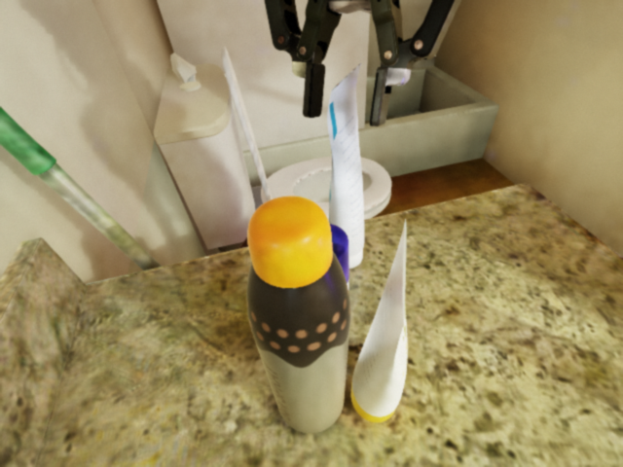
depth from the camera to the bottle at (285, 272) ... 12.0 cm
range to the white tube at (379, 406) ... 19.9 cm
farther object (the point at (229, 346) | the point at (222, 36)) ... The point at (222, 36)
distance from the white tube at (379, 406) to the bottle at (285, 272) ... 13.0 cm
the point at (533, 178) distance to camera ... 163.2 cm
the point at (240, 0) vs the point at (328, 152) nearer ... The point at (240, 0)
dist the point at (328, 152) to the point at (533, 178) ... 104.0 cm
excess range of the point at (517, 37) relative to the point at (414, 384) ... 128.5 cm
